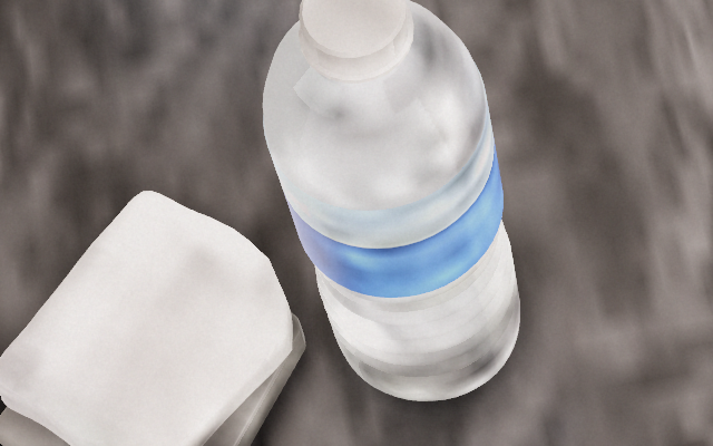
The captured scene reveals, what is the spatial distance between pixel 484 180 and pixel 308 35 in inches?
3.39

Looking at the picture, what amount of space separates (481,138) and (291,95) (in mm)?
58

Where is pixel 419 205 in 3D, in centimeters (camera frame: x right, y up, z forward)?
(1.7, 0.5, 68.7)

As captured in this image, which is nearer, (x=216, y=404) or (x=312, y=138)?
(x=312, y=138)

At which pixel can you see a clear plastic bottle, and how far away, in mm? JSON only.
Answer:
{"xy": [402, 202], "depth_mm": 683}

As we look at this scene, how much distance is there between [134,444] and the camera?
0.791 meters

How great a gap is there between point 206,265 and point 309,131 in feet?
0.522

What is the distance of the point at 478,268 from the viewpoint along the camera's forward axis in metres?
0.751

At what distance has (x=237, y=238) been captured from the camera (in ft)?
2.702

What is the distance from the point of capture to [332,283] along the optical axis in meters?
0.756

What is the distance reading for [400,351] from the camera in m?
0.774

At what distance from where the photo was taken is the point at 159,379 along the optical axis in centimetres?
80.2

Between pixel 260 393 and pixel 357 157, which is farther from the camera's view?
pixel 260 393

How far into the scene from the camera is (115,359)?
80.7 centimetres

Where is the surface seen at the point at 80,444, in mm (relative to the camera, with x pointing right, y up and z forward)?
(-89, -71, 798)

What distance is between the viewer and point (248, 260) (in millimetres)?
820

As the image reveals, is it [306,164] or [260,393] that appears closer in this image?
[306,164]

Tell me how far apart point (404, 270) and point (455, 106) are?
6.7 centimetres
